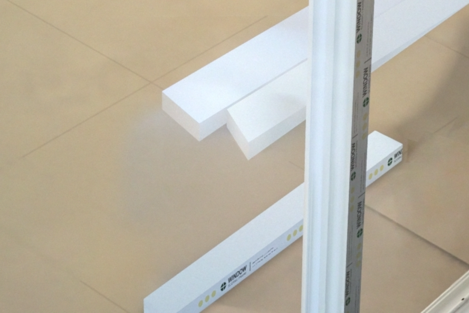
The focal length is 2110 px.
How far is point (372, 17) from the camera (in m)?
3.384
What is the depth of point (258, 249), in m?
4.364
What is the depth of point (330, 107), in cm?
348.2
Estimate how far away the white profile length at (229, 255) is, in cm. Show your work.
Actual size ~ 9.0 cm
Edge pixels: (220, 242), (246, 277)
Size in pixels = sqrt((246 - 220)**2 + (277 - 242)**2) = 44 px
Distance from the camera = focal length * actual size / size in pixels = 2110 * 9.0 / 44 = 431.6 cm
